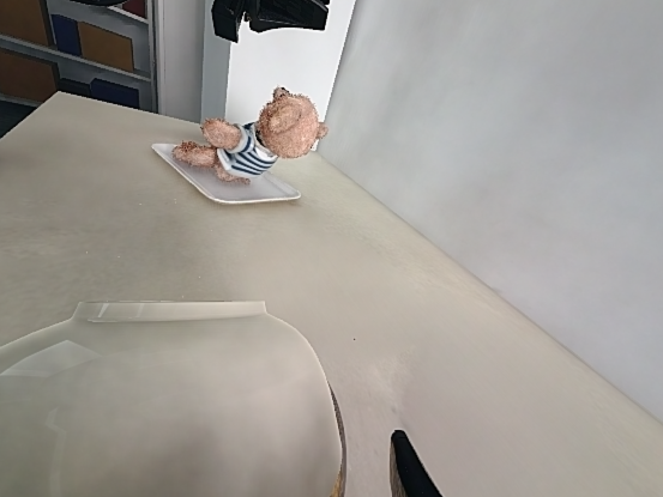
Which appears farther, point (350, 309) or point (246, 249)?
point (246, 249)

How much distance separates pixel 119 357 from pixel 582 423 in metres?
0.422

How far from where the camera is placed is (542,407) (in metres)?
0.264

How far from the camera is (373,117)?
777mm

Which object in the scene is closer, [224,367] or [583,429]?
[224,367]

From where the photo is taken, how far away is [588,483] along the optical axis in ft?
0.676

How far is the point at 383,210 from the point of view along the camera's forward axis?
0.678 m

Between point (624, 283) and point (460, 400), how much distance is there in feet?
1.049

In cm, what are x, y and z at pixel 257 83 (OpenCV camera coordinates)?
(-22.4, -51.4, 83.6)

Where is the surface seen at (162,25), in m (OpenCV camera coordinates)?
(-0.847, -1.130, 1.408)

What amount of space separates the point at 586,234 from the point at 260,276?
1.602 feet

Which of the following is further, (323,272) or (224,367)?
(323,272)

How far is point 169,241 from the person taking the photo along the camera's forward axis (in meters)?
0.322

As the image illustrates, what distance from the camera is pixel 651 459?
0.804ft

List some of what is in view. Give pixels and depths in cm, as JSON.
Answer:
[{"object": "brown teddy bear", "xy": [291, 131], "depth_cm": 42.6}]

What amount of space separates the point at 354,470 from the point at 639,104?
56.9 cm

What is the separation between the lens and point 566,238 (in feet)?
1.280

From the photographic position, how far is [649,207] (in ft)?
1.050
